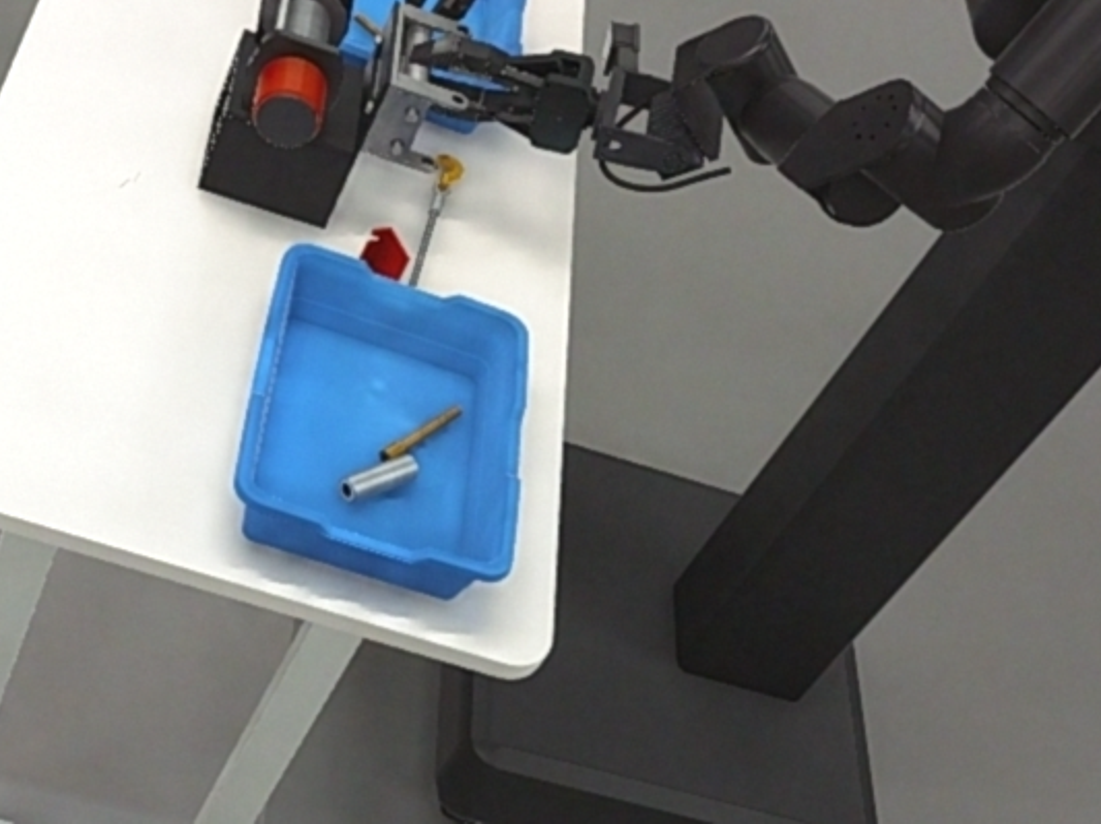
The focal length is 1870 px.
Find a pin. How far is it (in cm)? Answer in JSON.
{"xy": [405, 445], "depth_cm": 165.9}
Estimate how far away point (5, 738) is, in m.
2.186
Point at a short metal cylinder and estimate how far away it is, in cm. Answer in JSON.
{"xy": [385, 478], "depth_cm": 160.9}
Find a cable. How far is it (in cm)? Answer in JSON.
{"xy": [441, 193], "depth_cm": 191.6}
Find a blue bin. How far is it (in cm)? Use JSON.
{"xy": [348, 366], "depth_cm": 171.5}
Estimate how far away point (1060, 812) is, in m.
2.765
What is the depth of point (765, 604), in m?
2.274
